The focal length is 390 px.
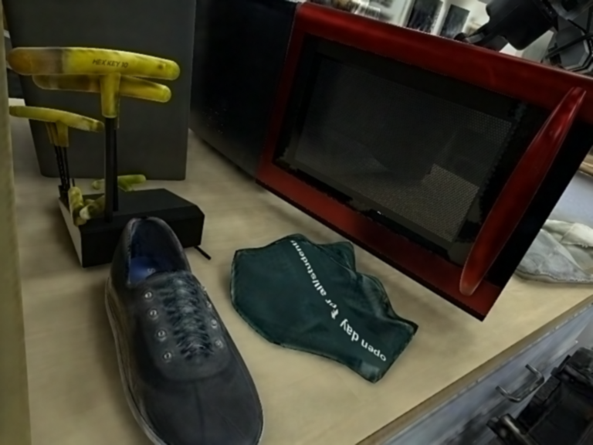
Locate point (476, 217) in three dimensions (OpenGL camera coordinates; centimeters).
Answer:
(19.8, 0.6, -43.4)

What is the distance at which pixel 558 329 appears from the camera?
63.1cm

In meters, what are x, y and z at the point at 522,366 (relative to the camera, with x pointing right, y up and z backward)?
(0.354, -0.226, -0.615)

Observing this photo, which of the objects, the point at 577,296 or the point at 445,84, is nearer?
the point at 445,84

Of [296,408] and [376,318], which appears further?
[376,318]

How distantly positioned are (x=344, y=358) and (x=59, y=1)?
491mm

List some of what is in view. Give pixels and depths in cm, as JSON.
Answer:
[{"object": "hex key", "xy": [82, 121], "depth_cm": 41.8}, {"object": "dark gray sneaker", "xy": [165, 318], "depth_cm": 27.8}, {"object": "microwave", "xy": [452, 164], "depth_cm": 43.9}, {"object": "teal cloth", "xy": [299, 297], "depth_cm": 39.4}]

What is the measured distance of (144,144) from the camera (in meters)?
0.565

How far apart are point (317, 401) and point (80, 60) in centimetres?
32.2

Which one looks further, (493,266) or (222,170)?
(222,170)

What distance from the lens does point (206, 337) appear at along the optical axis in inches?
11.27

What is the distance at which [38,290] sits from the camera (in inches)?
14.03

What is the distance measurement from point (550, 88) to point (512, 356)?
350 mm

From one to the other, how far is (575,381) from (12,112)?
80.4 cm

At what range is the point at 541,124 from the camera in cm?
38.1

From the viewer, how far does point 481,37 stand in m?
0.495

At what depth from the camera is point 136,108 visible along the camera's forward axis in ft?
1.752

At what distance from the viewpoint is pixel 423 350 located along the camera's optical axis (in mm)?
421
